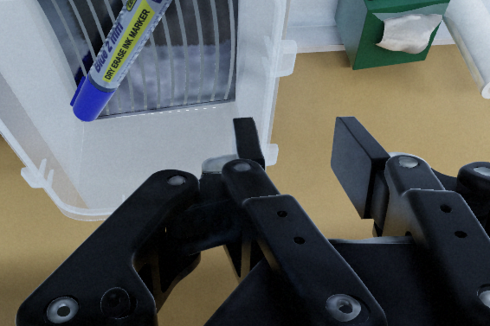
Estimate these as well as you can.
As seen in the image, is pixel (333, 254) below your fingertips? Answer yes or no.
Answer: Yes.
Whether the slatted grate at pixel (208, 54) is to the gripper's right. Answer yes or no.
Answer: No.
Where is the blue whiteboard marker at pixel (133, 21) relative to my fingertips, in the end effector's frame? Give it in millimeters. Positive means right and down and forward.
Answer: (-65, -32, 70)
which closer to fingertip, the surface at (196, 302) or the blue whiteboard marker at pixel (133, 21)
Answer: blue whiteboard marker at pixel (133, 21)
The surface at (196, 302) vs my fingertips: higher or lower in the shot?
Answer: Lower.
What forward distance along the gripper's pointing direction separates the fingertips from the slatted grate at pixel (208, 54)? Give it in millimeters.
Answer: 110
